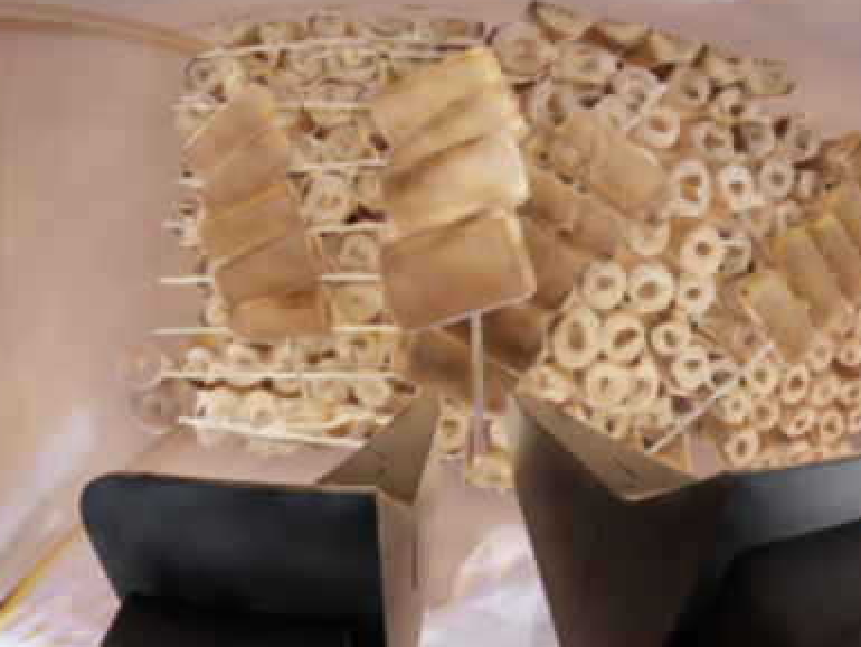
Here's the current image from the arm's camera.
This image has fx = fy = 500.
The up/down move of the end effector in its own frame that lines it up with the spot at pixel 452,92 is 0.075 meters up.
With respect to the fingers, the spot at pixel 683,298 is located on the right.
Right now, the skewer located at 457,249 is 0.039 meters from the gripper tips.
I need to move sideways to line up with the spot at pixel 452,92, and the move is 0.002 meters to the left.
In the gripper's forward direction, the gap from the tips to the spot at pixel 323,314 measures 0.074 meters.
